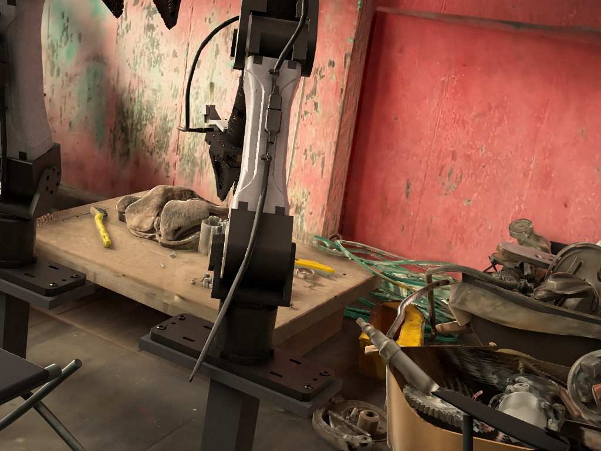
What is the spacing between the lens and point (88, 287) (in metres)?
1.078

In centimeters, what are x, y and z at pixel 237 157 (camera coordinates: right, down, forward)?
(-9.4, -10.1, 133.2)

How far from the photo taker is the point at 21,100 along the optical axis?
1004mm

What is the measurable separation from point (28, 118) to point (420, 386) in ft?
1.821

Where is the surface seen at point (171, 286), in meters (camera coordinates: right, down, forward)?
(-0.176, 0.083, 1.209)

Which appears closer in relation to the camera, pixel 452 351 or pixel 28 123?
pixel 28 123

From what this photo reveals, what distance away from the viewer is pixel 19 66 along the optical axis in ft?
3.229

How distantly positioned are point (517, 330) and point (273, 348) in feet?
1.136

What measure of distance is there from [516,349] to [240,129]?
51.0 centimetres

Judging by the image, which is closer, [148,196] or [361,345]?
[361,345]

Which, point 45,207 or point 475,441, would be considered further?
point 45,207

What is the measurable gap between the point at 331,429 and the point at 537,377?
0.256 metres

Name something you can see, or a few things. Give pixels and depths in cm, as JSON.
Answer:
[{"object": "folding stool", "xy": [33, 374], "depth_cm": 77.7}]

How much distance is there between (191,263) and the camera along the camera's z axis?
130.5 cm

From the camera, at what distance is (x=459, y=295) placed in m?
1.172

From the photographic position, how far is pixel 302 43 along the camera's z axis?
1019mm

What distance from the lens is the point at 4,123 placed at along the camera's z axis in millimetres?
1013

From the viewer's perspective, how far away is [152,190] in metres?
1.416
